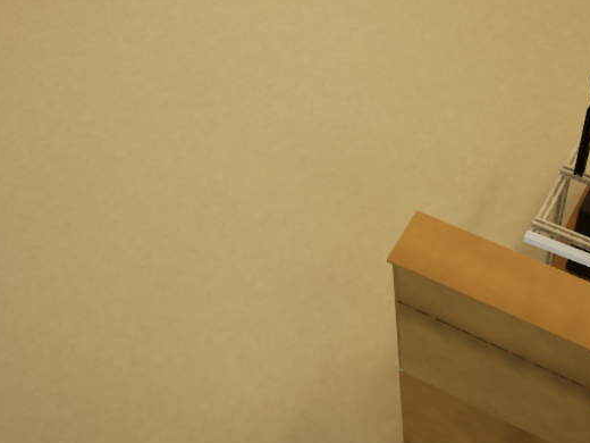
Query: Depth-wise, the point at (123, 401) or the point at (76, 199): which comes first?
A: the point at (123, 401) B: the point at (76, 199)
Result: A
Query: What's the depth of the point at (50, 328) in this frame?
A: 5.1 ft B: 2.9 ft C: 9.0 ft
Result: C
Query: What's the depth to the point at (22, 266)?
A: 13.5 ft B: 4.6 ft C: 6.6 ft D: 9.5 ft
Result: D
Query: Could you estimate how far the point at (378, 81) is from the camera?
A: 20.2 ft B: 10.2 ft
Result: B
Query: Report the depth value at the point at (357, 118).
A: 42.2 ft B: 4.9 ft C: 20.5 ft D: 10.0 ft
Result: D
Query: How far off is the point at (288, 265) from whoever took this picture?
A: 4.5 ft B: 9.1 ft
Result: B
